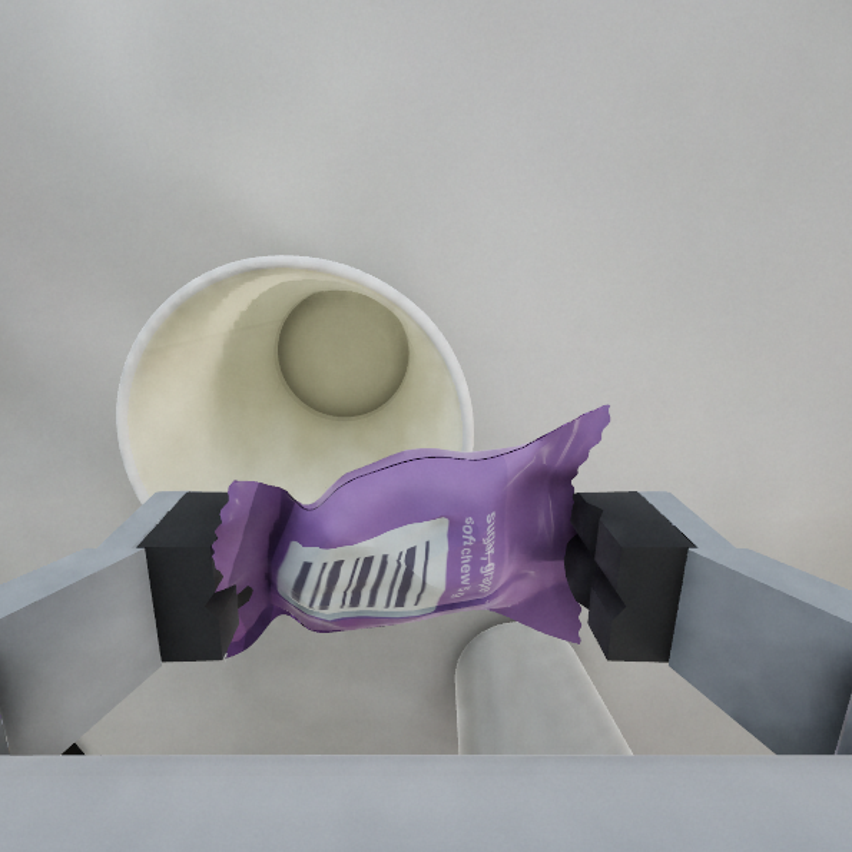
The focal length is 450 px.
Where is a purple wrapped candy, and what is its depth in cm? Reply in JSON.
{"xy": [385, 516], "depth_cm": 6.0}
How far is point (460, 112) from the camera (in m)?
0.195
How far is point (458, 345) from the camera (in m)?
0.219
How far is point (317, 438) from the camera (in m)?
0.192
